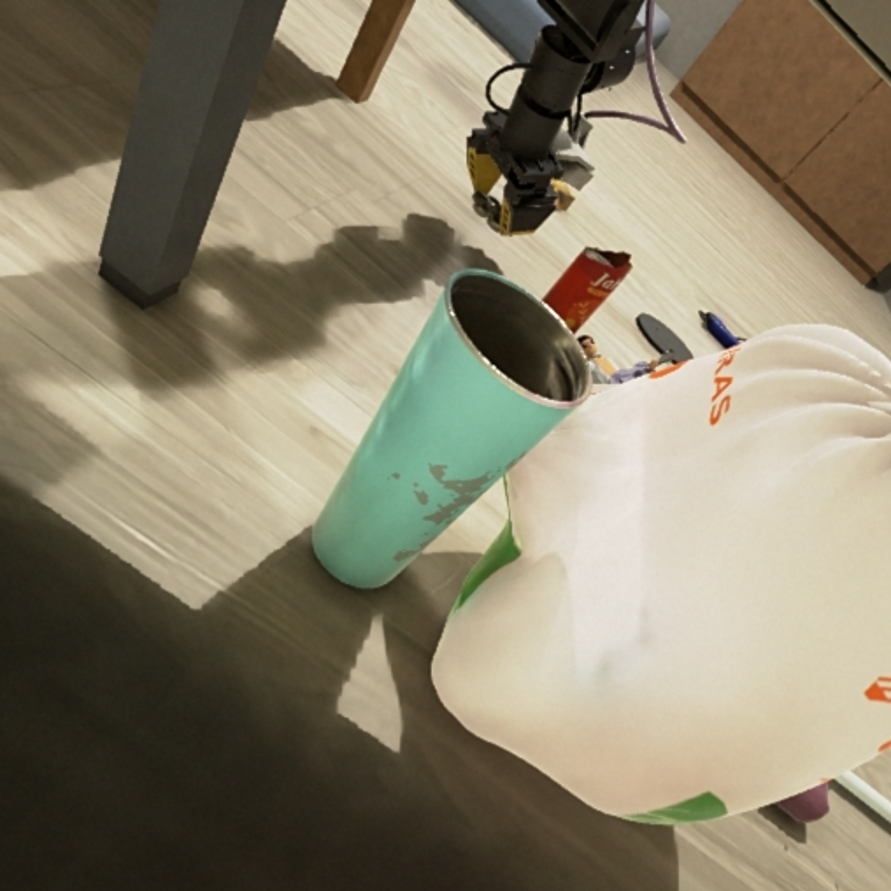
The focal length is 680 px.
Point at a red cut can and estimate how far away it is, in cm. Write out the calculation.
Location: (583, 299)
Edges: (570, 265), (606, 298)
Size in pixels = √((606 - 570)² + (298 - 265)²) = 49 px
Actual size ≈ 5.6 cm
Distance = focal length × actual size / size in pixels = 680 × 5.6 / 49 = 77.7 cm
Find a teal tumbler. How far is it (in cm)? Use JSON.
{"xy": [409, 451], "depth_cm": 36.3}
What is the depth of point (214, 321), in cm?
52.3
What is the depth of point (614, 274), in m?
0.747
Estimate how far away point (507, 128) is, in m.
0.704
